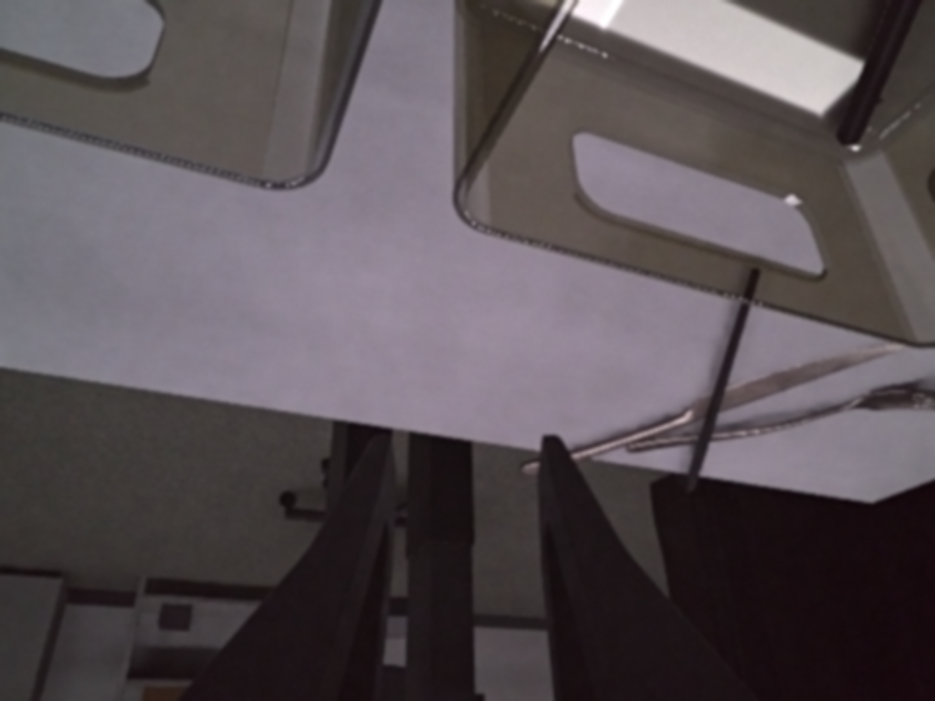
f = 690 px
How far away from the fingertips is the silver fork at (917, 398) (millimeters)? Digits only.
354
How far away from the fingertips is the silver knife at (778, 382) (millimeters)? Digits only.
290
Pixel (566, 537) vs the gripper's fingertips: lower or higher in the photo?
lower
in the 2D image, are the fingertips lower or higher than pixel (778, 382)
lower
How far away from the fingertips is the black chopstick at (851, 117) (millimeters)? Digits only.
167
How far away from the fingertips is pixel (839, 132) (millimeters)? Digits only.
170
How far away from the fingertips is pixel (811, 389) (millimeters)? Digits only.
315
